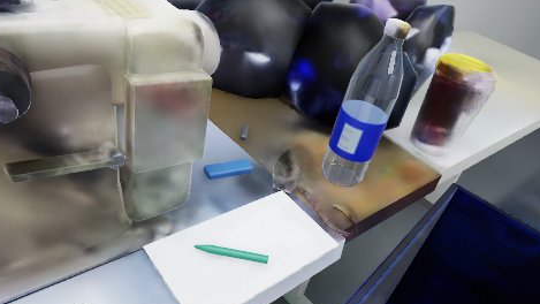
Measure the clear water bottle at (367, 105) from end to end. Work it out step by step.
Actual span ≈ 21.2 cm
Opposite edges: (337, 185), (393, 38)
Span in pixels = sqrt((393 - 337)^2 + (185 - 38)^2) = 157 px
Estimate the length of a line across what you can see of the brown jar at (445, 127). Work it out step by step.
Actual span ≈ 13.9 cm
Opposite edges: (434, 156), (462, 84)
Span in pixels = sqrt((462 - 434)^2 + (156 - 84)^2) = 77 px
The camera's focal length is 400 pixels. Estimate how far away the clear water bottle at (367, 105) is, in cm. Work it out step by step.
Depth = focal length * actual span / span in pixels = 400 * 21.2 / 157 = 54.0 cm
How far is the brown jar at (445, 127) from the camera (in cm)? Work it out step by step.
Depth = focal length * actual span / span in pixels = 400 * 13.9 / 77 = 72.2 cm
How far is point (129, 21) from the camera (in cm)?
33.2
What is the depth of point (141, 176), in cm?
40.9
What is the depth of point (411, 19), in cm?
78.0
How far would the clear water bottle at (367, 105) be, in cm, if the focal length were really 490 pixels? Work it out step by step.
Depth = focal length * actual span / span in pixels = 490 * 21.2 / 157 = 66.2 cm
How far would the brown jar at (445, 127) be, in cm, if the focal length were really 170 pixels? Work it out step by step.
Depth = focal length * actual span / span in pixels = 170 * 13.9 / 77 = 30.7 cm
